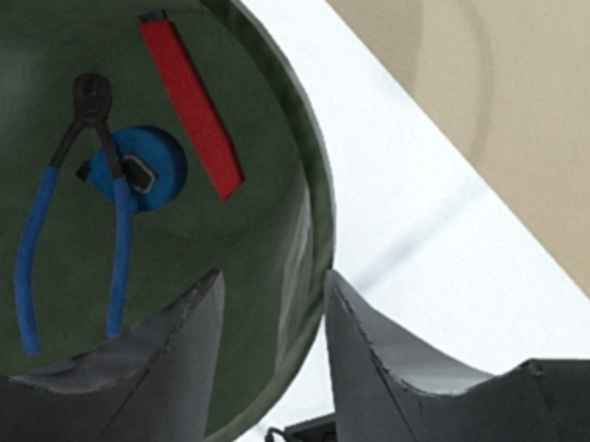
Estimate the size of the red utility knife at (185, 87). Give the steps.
True span ≈ 14.0 cm
Endpoints: (147, 12), (236, 189)
Apparent span = sqrt((236 - 147)^2 + (189 - 12)^2) = 198 px
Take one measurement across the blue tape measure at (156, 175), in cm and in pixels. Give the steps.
True span ≈ 6.0 cm
Endpoints: (143, 124), (164, 205)
Apparent span = sqrt((164 - 143)^2 + (205 - 124)^2) = 84 px
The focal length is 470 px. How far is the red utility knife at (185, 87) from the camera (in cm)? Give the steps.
Depth = focal length * true span / apparent span = 470 * 14.0 / 198 = 33.2 cm
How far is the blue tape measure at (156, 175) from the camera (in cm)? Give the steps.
Depth = focal length * true span / apparent span = 470 * 6.0 / 84 = 33.6 cm
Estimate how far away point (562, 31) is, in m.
0.30
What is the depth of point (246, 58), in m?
0.34
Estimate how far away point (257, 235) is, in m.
0.35
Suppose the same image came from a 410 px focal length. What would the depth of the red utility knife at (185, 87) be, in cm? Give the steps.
Depth = focal length * true span / apparent span = 410 * 14.0 / 198 = 29.0 cm
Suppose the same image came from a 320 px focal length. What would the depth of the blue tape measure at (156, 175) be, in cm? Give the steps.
Depth = focal length * true span / apparent span = 320 * 6.0 / 84 = 22.9 cm
